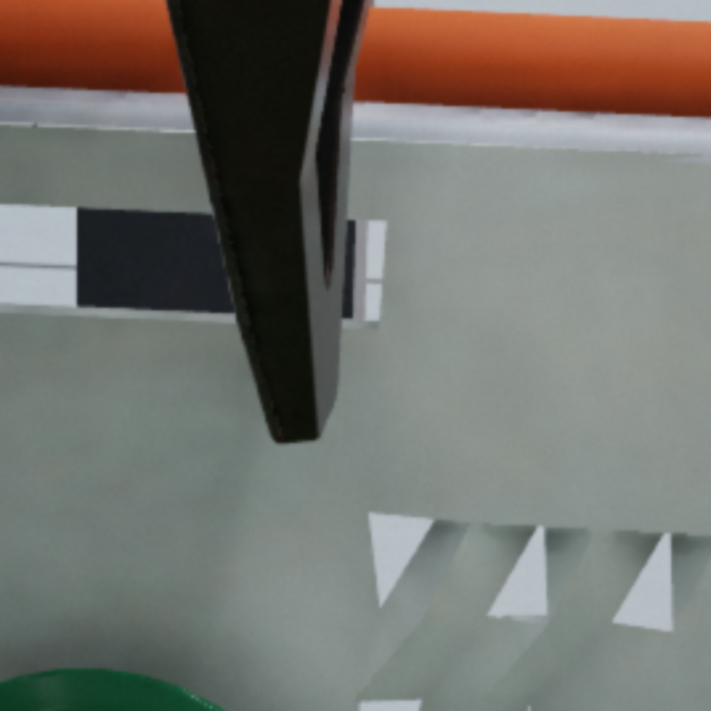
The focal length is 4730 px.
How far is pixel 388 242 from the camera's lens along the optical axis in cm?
52.5

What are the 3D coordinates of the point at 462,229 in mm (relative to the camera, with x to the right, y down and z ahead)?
(12, -14, 524)

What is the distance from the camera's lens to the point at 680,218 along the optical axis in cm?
52.3

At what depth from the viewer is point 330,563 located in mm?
533

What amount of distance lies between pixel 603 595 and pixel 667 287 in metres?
0.036

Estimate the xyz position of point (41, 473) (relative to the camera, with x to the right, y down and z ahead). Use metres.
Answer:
(-0.035, 0.013, 0.533)

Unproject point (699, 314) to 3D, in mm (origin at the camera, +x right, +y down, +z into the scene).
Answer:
(38, -5, 524)

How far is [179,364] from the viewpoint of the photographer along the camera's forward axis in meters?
0.529

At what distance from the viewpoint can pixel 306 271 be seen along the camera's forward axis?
464mm

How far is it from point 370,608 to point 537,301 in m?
0.040

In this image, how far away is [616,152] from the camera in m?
0.522

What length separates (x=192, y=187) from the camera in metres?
0.526

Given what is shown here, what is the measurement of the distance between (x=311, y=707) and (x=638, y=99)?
0.078 meters

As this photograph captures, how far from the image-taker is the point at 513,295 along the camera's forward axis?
0.525 m

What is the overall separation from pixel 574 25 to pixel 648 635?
0.069m

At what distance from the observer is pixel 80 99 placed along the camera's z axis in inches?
20.82
